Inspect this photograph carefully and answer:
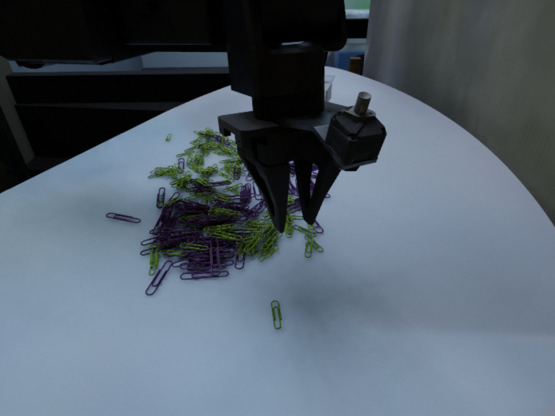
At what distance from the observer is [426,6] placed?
871mm

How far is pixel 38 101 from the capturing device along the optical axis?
1816 mm

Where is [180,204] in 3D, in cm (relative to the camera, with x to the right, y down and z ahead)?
(-12.1, -0.5, 47.3)

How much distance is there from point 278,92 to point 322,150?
0.056 metres

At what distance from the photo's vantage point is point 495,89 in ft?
1.947

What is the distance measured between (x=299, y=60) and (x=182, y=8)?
131 mm

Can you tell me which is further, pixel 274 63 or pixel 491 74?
pixel 491 74

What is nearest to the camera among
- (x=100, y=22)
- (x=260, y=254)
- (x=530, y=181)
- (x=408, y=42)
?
(x=100, y=22)

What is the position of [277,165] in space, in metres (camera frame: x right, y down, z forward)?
(0.000, -0.031, 0.279)

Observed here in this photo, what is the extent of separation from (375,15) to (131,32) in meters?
1.654

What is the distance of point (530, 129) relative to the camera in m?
0.512

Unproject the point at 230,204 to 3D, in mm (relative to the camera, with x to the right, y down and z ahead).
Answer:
(-58, -4, 474)

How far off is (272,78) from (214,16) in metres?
0.106

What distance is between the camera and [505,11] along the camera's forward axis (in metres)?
0.565

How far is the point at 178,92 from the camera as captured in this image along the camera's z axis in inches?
70.42

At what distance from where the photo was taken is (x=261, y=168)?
0.283 m

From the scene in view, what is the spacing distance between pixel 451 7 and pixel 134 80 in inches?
56.59

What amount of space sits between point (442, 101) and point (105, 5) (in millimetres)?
667

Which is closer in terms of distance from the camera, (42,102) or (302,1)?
(302,1)

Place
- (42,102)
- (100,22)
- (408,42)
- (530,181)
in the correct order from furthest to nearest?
(42,102) > (408,42) > (530,181) > (100,22)

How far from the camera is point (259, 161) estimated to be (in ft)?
0.954

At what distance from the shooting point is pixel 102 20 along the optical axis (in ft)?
1.119

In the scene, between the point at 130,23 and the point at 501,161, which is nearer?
the point at 130,23
